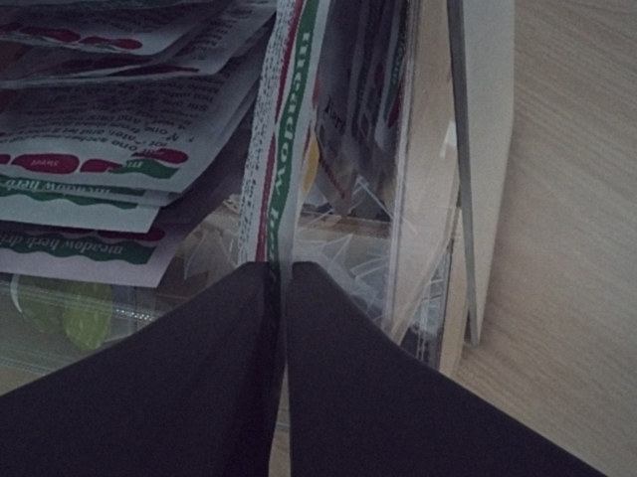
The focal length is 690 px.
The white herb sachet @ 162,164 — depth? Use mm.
Roughly 169 millimetres

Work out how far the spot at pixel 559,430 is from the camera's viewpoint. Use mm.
Roughly 319 millimetres

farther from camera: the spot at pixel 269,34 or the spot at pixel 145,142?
The spot at pixel 269,34

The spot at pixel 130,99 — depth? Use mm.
Roughly 190 millimetres

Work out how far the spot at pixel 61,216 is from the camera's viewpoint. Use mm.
Roughly 163 millimetres

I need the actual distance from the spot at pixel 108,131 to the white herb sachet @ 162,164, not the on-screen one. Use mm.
Roughly 21 millimetres

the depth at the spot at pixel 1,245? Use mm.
Roughly 186 millimetres

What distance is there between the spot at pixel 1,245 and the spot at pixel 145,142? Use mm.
Roughly 50 millimetres

